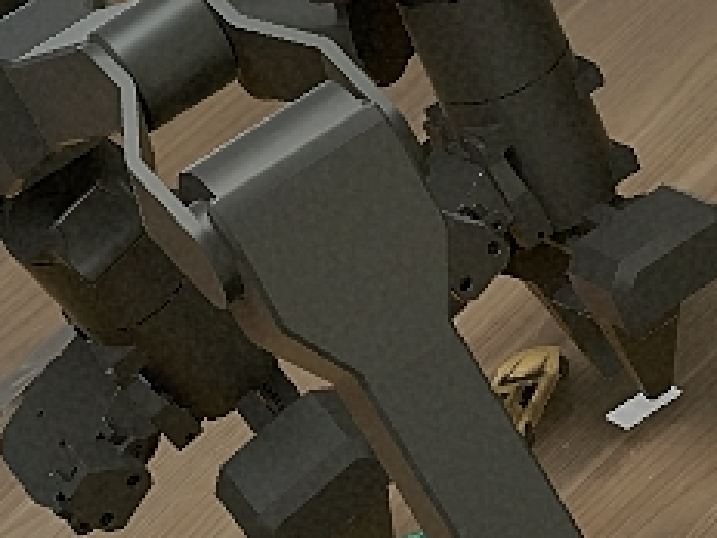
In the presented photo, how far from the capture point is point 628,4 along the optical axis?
10.982 feet

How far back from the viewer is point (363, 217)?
8.033 feet

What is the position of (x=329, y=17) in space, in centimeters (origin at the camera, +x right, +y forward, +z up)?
(-1.2, 293.8, 10.0)

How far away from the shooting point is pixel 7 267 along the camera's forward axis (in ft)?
11.05

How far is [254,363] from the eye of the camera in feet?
9.12

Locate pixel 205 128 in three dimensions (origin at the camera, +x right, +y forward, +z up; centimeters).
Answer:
(-7.0, 341.2, 6.5)

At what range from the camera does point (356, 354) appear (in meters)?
2.45

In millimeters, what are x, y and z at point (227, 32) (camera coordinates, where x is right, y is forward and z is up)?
(-44, 2510, 80)

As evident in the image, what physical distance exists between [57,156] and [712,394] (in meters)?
0.45

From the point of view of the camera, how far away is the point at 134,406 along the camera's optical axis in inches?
109.04

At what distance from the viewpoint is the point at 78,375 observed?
2.79 metres

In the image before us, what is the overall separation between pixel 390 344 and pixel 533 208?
489mm

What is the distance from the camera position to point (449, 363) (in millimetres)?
2460

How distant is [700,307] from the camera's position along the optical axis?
3.08 metres
